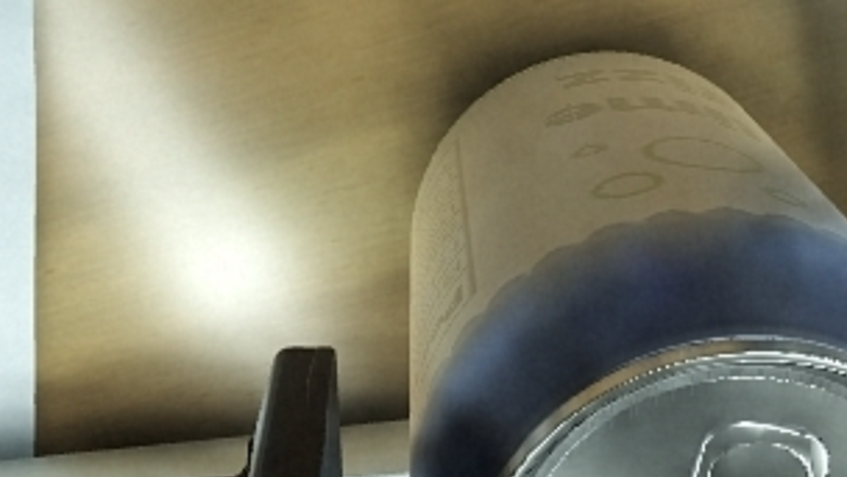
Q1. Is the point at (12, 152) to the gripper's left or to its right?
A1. left

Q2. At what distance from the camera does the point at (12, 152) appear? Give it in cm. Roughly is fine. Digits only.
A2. 24

